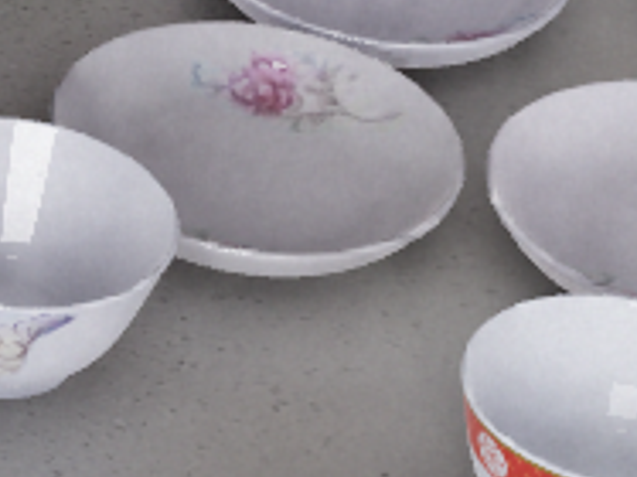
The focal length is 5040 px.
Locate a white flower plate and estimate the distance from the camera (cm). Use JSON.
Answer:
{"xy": [267, 189], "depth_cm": 183.9}

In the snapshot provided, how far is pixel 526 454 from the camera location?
1641mm

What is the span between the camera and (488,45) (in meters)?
1.908

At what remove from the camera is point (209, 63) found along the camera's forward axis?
74.26 inches

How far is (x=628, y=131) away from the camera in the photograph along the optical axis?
1.895m

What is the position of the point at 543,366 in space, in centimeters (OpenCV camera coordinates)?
(7.7, 4.4, 172.3)

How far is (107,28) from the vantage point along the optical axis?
1.925 meters

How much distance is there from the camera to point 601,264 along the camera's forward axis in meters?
1.830

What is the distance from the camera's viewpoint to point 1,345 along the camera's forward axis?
1680 mm

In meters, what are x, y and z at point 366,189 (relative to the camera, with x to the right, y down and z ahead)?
(0.017, -0.018, 1.847)

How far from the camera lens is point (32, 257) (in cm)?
176.4

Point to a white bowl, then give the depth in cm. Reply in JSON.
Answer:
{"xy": [1, 236], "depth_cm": 176.4}
